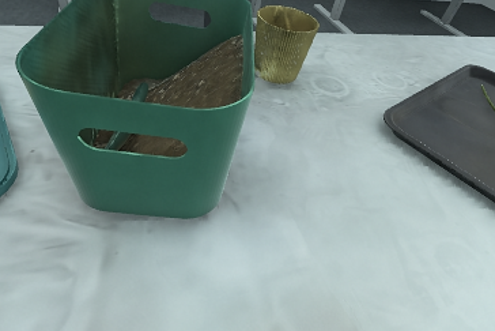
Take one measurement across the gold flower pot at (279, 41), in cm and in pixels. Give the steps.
Actual span ≈ 12.8 cm
Edges: (281, 84), (289, 6)
Apparent span = √((289 − 281)² + (84 − 6)²) = 78 px
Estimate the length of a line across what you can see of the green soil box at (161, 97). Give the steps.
Actual span ≈ 16.2 cm
Edges: (19, 74), (247, 112)
Apparent span = √((247 − 19)² + (112 − 74)²) = 231 px
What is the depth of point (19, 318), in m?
0.238
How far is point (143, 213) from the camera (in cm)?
30.5
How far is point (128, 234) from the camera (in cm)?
29.9
